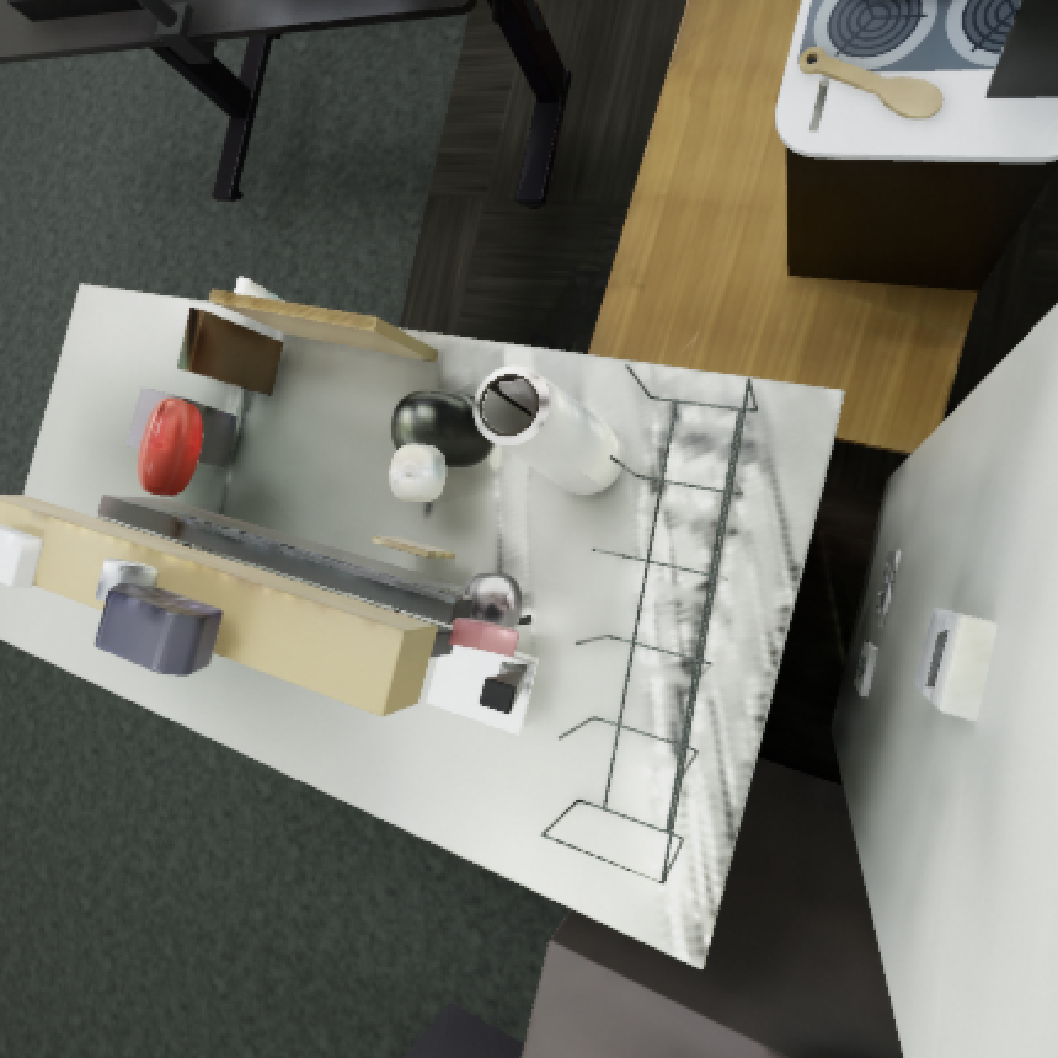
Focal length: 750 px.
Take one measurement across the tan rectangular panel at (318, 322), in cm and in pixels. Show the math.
Real size ≈ 21.5 cm
Edges: (209, 302), (425, 343)
Apparent size = sqrt((425 - 209)^2 + (343 - 302)^2) = 220 px
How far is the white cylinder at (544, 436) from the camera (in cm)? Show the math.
Real size ≈ 5.5 cm
Edges: (526, 464), (570, 398)
Apparent size = sqrt((570 - 526)^2 + (464 - 398)^2) = 79 px
Depth = focal length * real size / apparent size = 750 * 5.5 / 79 = 52.2 cm
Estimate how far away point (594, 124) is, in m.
1.882
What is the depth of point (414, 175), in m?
2.079
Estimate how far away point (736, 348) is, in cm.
133.7
